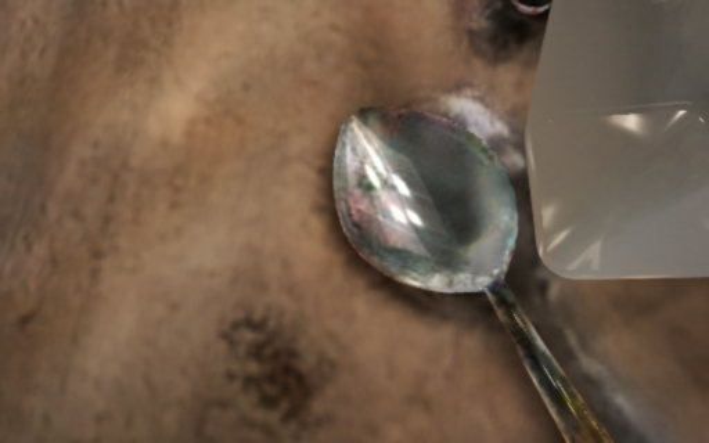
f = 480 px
* **nearer item, the surface at x=35, y=226 vs the surface at x=381, y=349:** the surface at x=381, y=349
* **the metal utensil at pixel x=445, y=222 depth estimate:** 4.6in
* **the surface at x=118, y=111 distance from viewpoint:** 6.1in
* **the surface at x=499, y=367 distance from viewpoint:** 4.4in
* **true distance the metal utensil at pixel x=445, y=222 to the surface at x=114, y=29:** 5.1in
* **the surface at x=122, y=258 depth from viewpoint:** 5.5in
* **measured depth of the surface at x=114, y=29:** 6.4in
